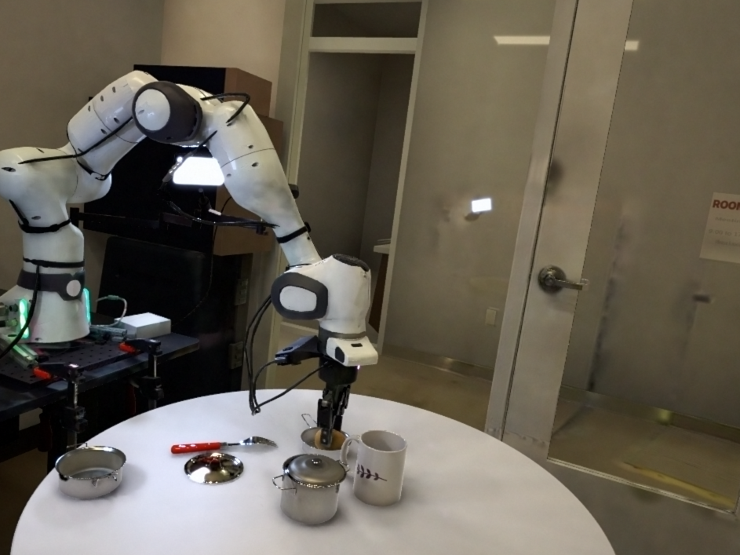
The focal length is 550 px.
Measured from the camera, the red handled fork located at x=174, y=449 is 0.98m away.
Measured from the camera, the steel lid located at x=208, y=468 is 0.94m away.
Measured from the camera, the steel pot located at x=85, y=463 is 0.89m away.
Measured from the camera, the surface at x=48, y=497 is 0.81m away.
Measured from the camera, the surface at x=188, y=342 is 1.34m away.
